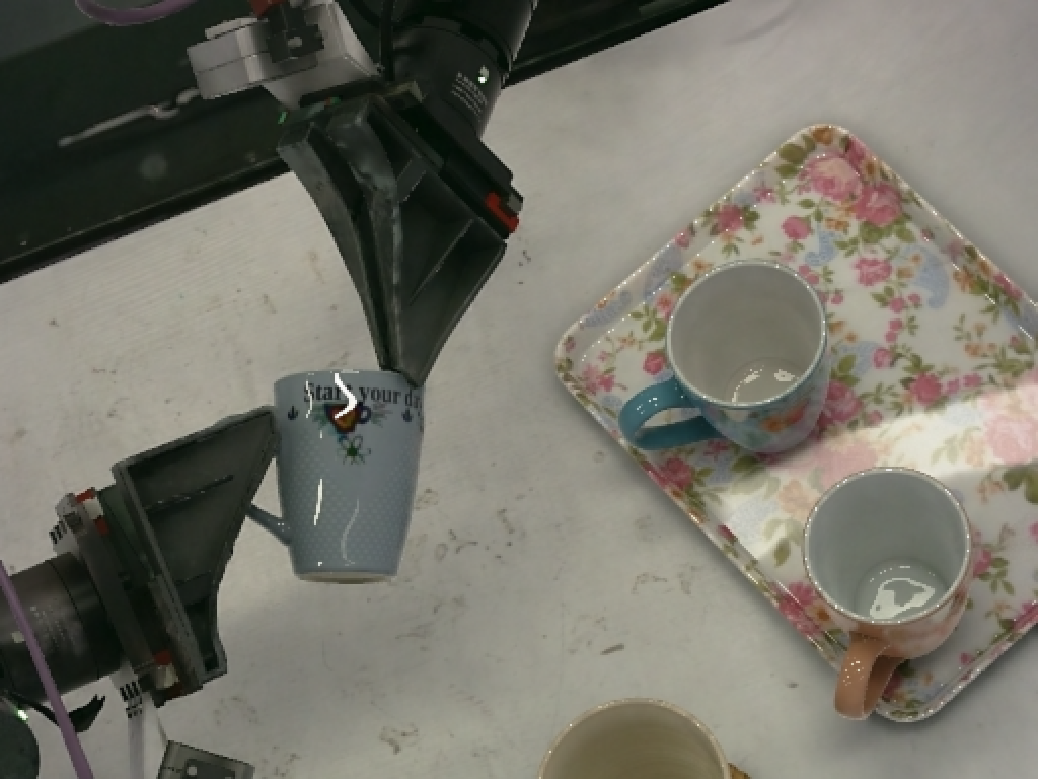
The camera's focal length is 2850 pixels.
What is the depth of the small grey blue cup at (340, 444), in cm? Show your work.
True size ≈ 9.9 cm
Edge pixels: (318, 581), (353, 369)
Size in the image = sqrt((353 - 318)^2 + (581 - 369)^2) = 215 px
Distance = focal length * true size / size in the image = 2850 * 9.9 / 215 = 131.2 cm
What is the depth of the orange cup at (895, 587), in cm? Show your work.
True size ≈ 10.2 cm
Edge pixels: (870, 469), (911, 658)
Size in the image = sqrt((911 - 870)^2 + (658 - 469)^2) = 193 px
Distance = focal length * true size / size in the image = 2850 * 10.2 / 193 = 150.6 cm
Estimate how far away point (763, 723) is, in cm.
147.8
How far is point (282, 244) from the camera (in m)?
1.646
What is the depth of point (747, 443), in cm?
149.5
